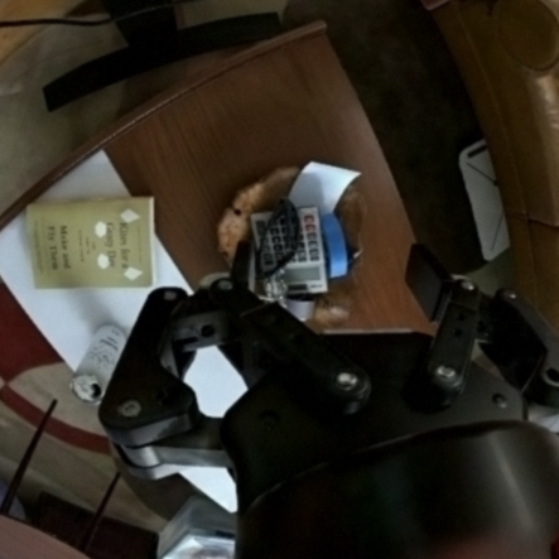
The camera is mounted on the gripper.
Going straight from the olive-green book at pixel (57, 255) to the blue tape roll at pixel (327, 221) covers 41.8 cm.
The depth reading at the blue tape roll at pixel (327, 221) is 48.4 cm.
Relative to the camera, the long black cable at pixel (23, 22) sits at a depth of 22.6 cm.
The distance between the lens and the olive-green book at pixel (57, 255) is 45.9 cm.
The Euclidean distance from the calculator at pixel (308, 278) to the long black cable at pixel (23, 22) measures 53.5 cm.
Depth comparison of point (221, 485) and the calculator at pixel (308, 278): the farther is point (221, 485).
